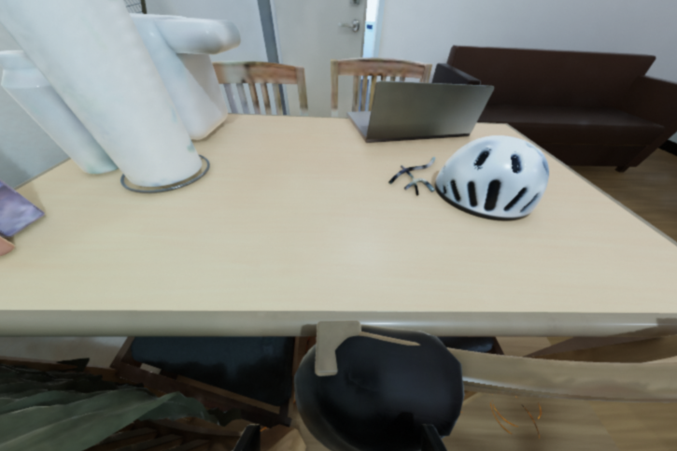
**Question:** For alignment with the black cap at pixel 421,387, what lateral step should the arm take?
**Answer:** right 48 millimetres

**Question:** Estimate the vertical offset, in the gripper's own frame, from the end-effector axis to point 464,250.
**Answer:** up 102 millimetres

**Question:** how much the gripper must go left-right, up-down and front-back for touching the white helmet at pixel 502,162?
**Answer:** right 271 millimetres, up 252 millimetres and forward 231 millimetres

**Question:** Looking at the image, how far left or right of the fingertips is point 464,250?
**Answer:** right 200 millimetres

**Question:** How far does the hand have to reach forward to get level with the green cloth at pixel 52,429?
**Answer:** 37 millimetres

